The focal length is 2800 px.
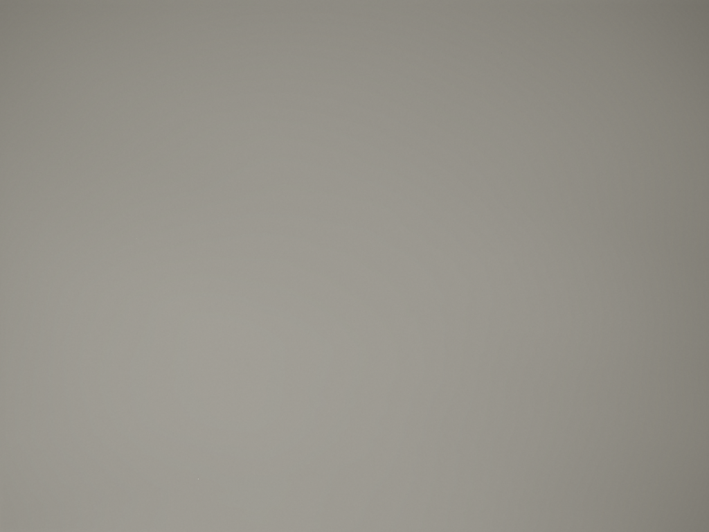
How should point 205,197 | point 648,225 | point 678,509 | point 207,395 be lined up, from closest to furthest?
point 648,225
point 678,509
point 205,197
point 207,395

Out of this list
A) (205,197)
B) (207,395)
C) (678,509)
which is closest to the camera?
(678,509)

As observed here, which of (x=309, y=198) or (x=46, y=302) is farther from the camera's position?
(x=46, y=302)

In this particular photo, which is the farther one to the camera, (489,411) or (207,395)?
(207,395)

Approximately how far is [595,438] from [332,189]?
19.62 inches

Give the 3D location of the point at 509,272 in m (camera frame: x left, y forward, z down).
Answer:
(-0.208, 3.742, 0.009)

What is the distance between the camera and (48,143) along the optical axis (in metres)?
4.254

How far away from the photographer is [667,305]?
358.2 centimetres

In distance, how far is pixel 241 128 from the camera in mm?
3928

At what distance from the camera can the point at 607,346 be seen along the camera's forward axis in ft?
12.154

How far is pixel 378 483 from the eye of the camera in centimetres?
423.0

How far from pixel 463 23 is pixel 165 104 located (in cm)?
64.4

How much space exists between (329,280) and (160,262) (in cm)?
35.6

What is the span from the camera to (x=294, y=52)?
375.5 centimetres

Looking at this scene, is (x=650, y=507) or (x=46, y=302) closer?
(x=650, y=507)

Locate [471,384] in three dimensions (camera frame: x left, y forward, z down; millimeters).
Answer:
(-165, 3939, 166)

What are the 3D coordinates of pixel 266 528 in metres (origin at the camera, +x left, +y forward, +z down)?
(0.142, 4.508, 0.423)

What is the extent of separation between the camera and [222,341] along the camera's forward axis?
427.0 centimetres

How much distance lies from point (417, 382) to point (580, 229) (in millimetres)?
507

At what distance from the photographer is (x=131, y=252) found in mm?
4285

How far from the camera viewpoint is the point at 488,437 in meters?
3.988

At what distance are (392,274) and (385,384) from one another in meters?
0.229

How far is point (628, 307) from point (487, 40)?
0.406m
